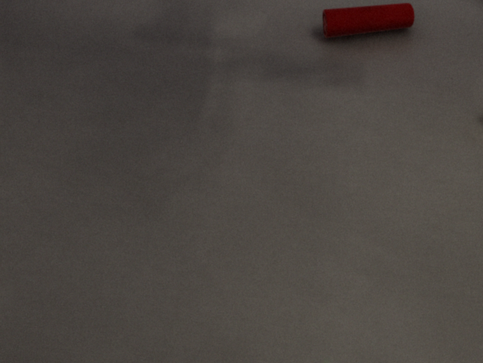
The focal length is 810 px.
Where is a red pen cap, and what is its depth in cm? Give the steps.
Position in the image: (339, 17)
Edge pixels: (367, 6), (369, 32)
Apparent size = √((369 - 367)² + (32 - 6)²) = 26 px
Physical size ≈ 1.1 cm
Distance = focal length · physical size / apparent size = 810 · 1.1 / 26 = 34.3 cm
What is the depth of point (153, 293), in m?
0.21
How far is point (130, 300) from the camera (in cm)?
21.3
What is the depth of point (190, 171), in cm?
26.2
